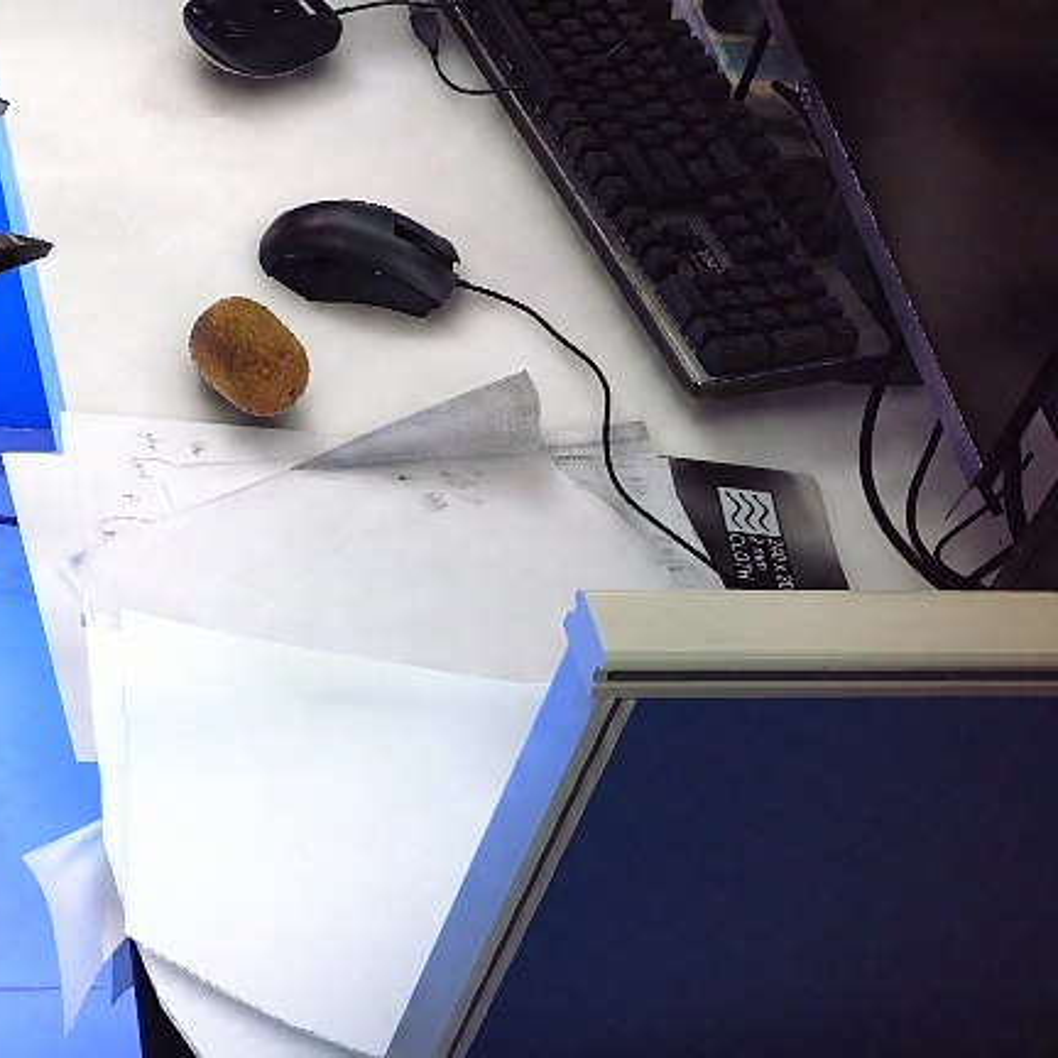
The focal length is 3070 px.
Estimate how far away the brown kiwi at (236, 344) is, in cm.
165.3
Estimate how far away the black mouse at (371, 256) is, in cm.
179.1
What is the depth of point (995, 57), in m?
1.563
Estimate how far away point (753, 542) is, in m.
1.692
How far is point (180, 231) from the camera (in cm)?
178.6
